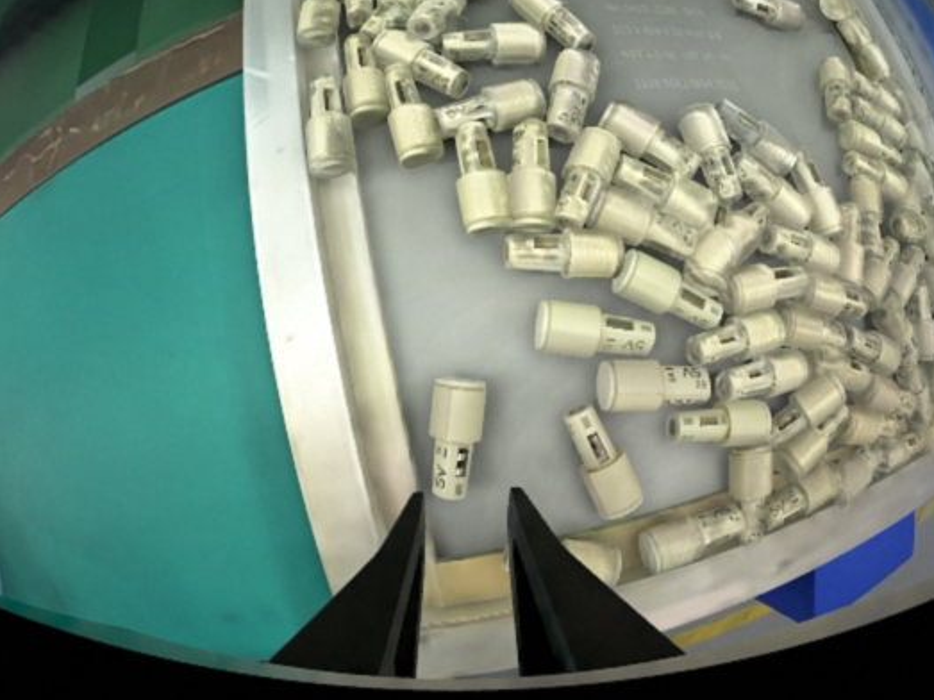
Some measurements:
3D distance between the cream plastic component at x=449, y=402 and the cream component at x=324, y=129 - 5 inches.
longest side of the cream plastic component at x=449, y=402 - 2 inches.
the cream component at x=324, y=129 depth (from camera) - 6 inches.
